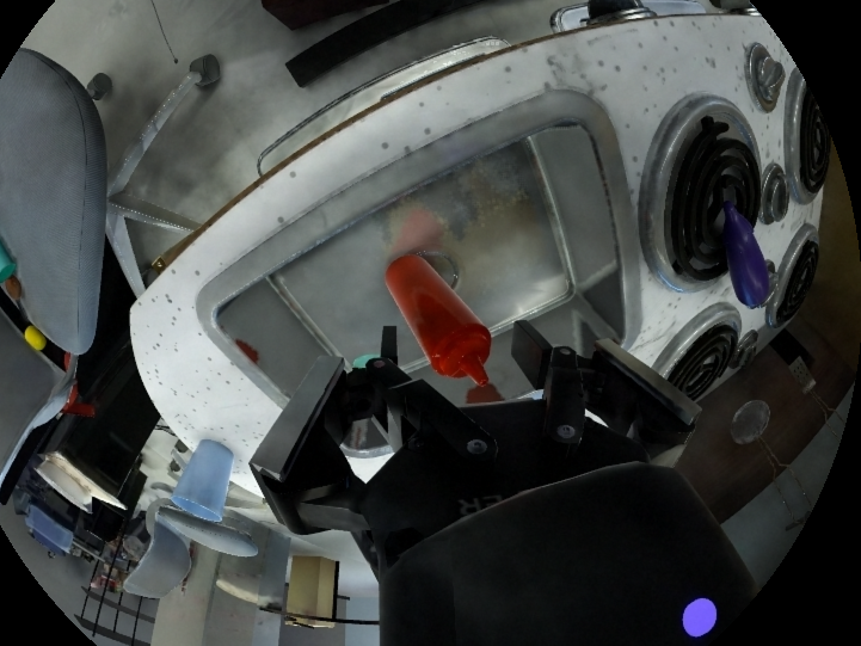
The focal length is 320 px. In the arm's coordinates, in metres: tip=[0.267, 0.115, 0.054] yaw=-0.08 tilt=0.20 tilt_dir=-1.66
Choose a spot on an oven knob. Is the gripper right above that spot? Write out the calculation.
Oven knob: pixel (600, 4)
Spot straight below the gripper: (443, 287)
Offset right in the picture ≈ 0.109 m
Offset up in the picture ≈ 0.210 m
Picture right, in the arm's axes = (cos(yaw), sin(yaw)) = (cos(-0.08), sin(-0.08)) = (0.997, -0.080)
Picture up, in the arm's axes = (-sin(yaw), cos(yaw)) = (0.080, 0.997)
Move = offset right · picture right + offset up · picture up = 0.109 · (0.997, -0.080) + 0.210 · (0.080, 0.997) = (0.125, 0.201) m
Goal = tip + move = (0.267, 0.115) + (0.125, 0.201) = (0.392, 0.316) m
Length of the move = √(0.125² + 0.201²) = 0.237 m
Lined up (within 0.02 m)? 0.237 ≥ 0.02, so no
